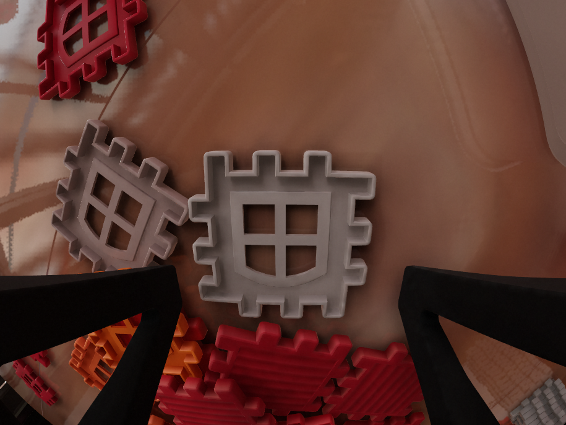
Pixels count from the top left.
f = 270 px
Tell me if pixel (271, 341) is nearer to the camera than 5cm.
No
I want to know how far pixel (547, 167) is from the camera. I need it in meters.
It's about 0.071m away.
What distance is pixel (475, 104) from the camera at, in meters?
Pixel (475, 104) sits about 0.068m away.
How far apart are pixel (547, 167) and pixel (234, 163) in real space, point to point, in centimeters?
Around 12.7cm, point to point.
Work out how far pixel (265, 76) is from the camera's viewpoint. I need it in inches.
It's 2.7in away.
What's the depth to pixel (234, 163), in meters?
The camera is 0.077m from pixel (234, 163).
